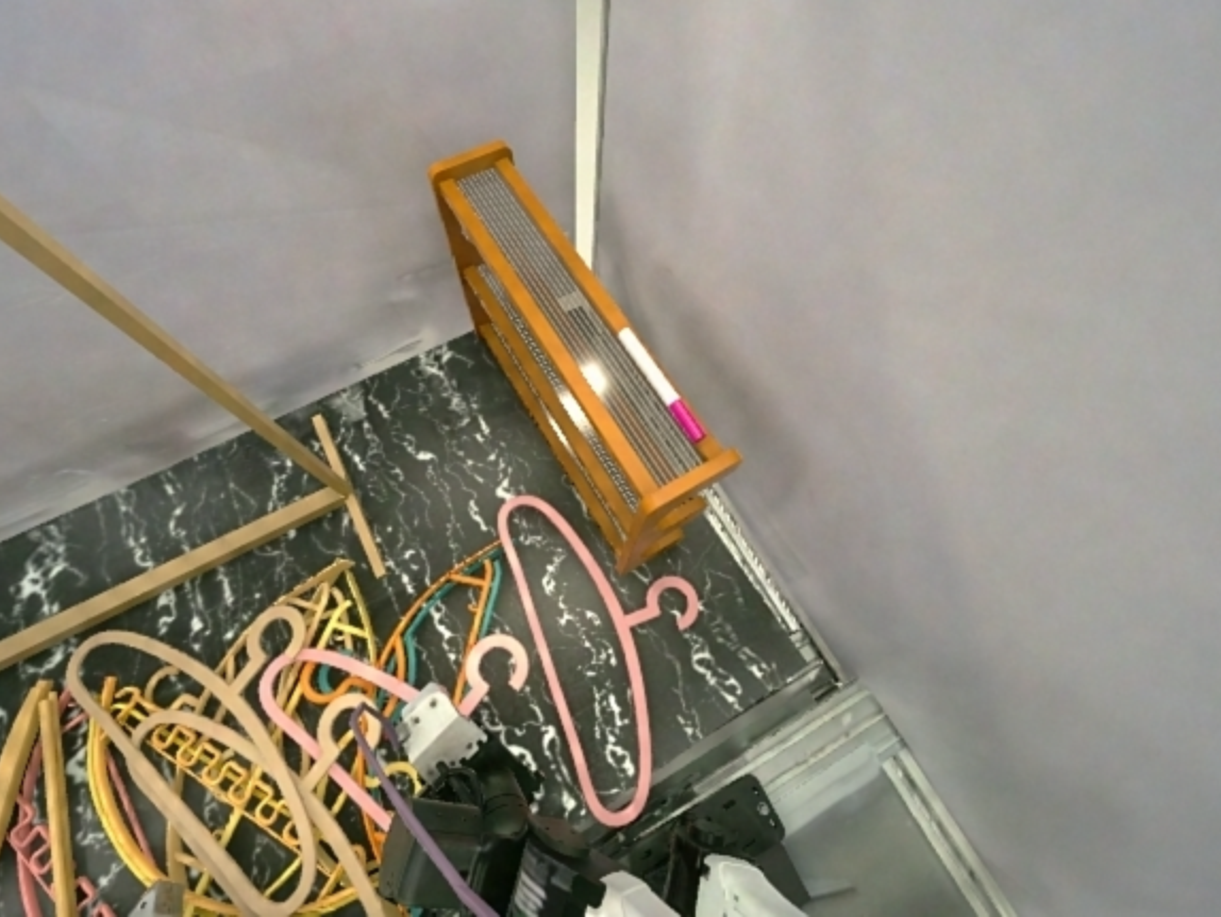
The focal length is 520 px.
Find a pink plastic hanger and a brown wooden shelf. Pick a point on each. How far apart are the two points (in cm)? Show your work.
Pink plastic hanger: at (620, 618), depth ~ 68.8 cm
Brown wooden shelf: at (611, 430), depth ~ 47.7 cm
Gap in the image plane ~ 23.8 cm
Depth gap = 68.8 - 47.7 = 21.1 cm
Straight-line distance = sqrt(gap in the image plane**2 + depth gap**2) = sqrt(23.8**2 + 21.1**2) = 31.8 cm
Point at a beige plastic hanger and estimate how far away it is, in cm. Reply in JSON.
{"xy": [273, 613], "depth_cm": 61.7}
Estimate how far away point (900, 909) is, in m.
0.590
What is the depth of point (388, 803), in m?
0.620
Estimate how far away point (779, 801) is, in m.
0.628
